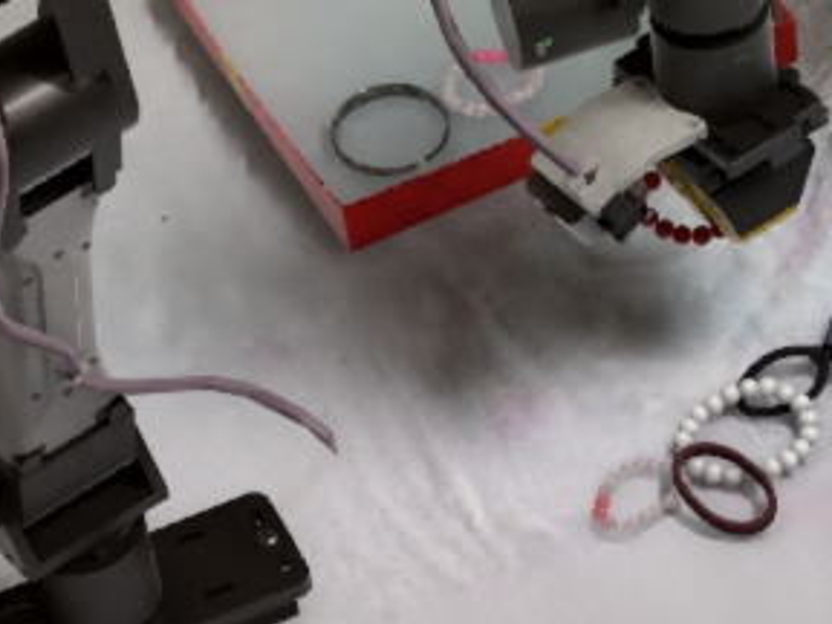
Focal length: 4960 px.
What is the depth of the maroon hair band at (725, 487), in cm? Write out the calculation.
Physical span ≈ 3.7 cm
Edges: (699, 514), (750, 462)
Apparent span = √((750 - 699)² + (514 - 462)²) = 73 px
Depth = focal length · physical span / apparent span = 4960 · 3.7 / 73 = 251.4 cm
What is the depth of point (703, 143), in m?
2.353
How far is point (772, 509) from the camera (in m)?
2.410
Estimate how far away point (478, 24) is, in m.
2.695
